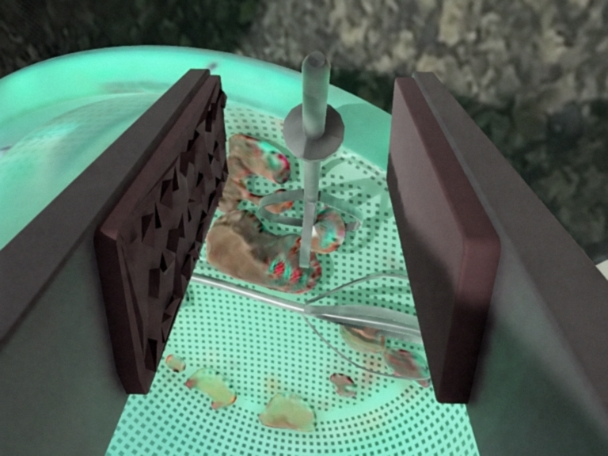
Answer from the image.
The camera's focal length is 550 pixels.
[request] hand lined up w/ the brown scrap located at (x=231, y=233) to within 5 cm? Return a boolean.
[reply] false
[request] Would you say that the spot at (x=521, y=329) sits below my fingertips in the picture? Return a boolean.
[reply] true
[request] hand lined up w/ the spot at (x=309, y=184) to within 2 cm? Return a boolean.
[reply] false
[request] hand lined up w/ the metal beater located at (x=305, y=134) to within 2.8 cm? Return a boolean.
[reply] true
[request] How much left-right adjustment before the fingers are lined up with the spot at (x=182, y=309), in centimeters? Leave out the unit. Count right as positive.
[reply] -8.0
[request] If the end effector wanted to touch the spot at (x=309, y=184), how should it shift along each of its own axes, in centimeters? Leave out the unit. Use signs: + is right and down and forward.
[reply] -0.2, 4.1, 6.6
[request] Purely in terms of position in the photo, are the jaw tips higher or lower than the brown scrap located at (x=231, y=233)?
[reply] higher
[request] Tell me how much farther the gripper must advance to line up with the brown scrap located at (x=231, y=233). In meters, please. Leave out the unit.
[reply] 0.140
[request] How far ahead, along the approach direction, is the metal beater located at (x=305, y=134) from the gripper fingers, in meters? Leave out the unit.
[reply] 0.029
